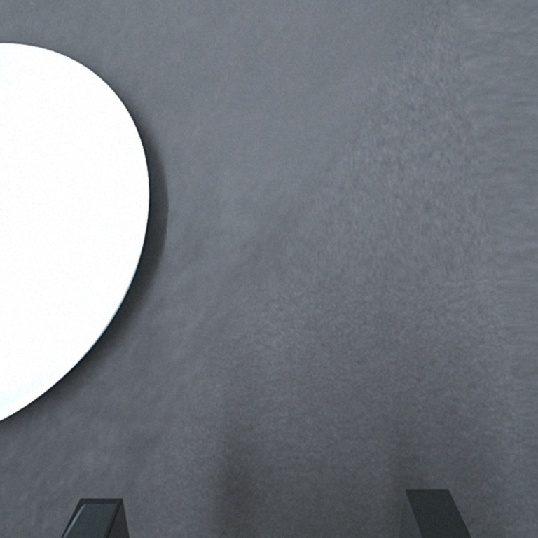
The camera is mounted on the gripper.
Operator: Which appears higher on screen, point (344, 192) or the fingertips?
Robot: In the image, point (344, 192) appears higher than the fingertips.
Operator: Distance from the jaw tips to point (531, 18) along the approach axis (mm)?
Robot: About 197 mm along the axis.
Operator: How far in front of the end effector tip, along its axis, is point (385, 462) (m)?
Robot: 0.060 m or so.
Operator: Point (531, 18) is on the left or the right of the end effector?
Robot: Should be right.
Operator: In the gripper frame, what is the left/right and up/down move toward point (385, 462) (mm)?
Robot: The gripper should go 46 mm right and 66 mm down.
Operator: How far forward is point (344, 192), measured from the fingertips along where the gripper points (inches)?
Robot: 5.7 in along the approach axis.
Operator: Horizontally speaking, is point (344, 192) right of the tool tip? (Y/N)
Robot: Y
